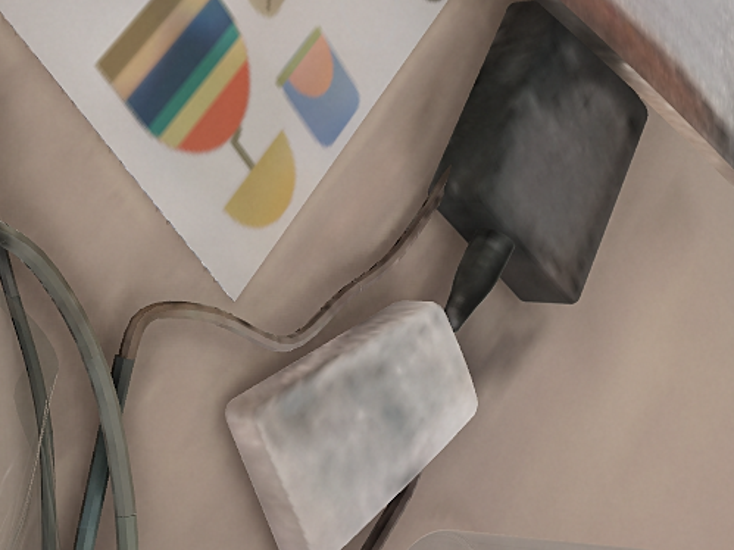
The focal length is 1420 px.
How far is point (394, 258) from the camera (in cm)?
51.4
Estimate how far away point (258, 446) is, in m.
0.462
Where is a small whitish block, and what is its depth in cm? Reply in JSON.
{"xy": [337, 475], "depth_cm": 48.1}
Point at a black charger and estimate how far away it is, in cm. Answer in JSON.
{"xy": [540, 208], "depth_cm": 54.5}
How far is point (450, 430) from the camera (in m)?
0.523
